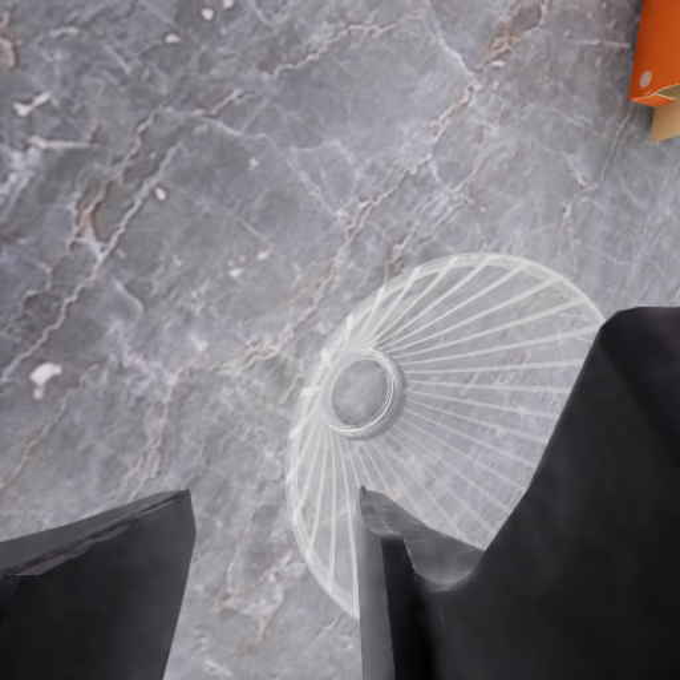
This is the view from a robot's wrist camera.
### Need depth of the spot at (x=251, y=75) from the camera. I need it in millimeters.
213

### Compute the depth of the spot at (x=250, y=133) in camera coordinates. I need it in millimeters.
215

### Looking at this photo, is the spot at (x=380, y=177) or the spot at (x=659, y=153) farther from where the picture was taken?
spot at (x=659, y=153)

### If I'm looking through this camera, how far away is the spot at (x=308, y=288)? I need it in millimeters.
229

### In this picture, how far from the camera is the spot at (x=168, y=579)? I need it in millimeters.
113

